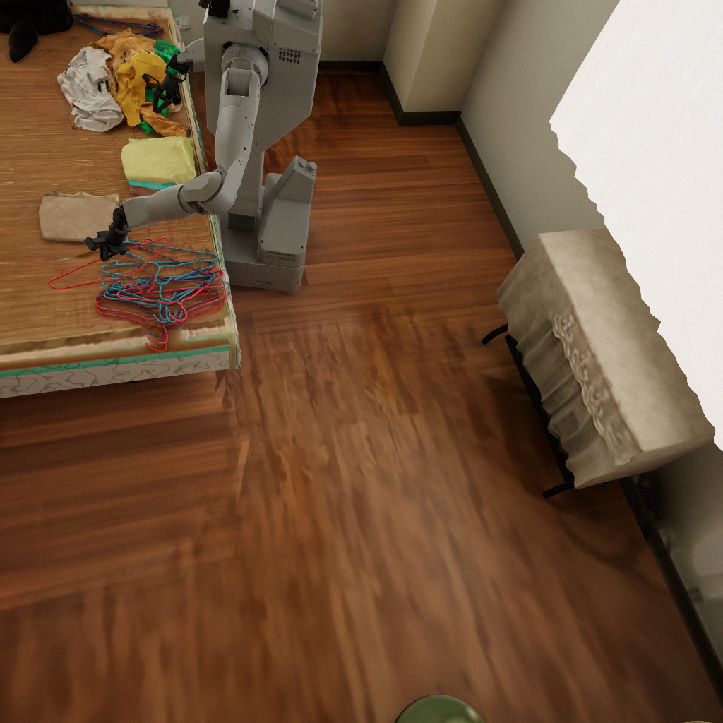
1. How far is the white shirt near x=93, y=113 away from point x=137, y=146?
About 31 cm
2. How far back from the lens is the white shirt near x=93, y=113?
About 257 cm
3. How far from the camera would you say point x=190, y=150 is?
About 245 cm
